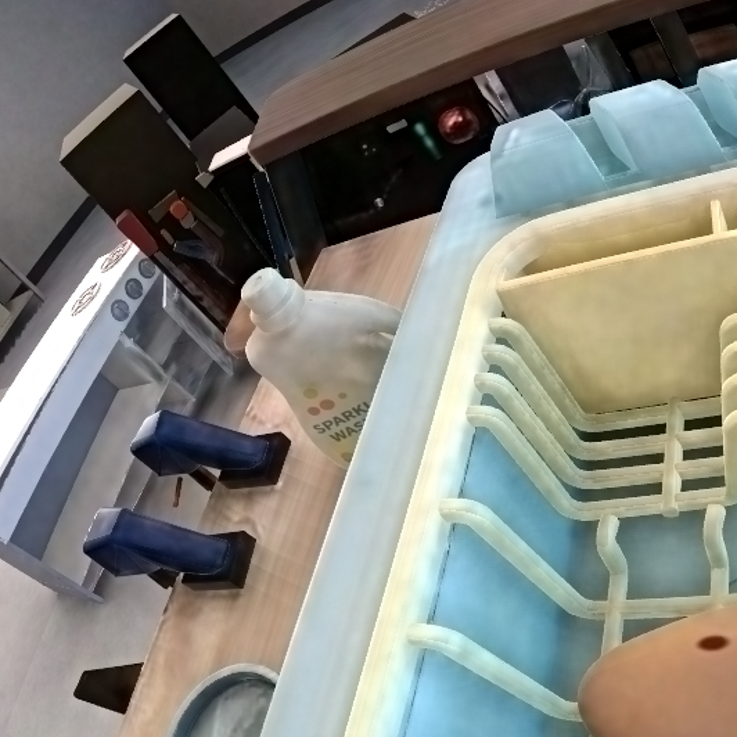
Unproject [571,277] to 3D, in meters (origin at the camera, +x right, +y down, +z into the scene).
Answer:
(0.046, -0.020, 0.149)

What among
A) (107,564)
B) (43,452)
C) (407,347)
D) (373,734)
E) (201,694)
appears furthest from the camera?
(43,452)

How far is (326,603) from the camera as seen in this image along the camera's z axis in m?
0.135

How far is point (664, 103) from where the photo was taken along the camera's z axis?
150 mm

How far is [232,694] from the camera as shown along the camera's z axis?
215 millimetres

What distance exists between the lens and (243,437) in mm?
301

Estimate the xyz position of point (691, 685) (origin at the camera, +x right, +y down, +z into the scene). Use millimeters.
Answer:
(54, 55, 99)

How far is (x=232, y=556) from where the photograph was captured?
275 mm

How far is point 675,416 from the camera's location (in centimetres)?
15.2

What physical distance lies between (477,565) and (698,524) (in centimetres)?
6.0

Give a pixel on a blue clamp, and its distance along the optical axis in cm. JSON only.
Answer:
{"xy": [144, 545], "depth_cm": 27.0}

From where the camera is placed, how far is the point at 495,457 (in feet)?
0.494

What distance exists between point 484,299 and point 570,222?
0.029 m

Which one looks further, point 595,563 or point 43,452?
point 43,452

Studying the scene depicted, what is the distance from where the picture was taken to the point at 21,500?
1428 mm

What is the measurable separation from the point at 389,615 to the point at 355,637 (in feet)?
0.048

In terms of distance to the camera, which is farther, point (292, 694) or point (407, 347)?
point (407, 347)

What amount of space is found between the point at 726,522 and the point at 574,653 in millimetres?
49

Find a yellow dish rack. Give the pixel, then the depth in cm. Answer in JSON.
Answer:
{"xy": [643, 283], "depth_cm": 14.2}
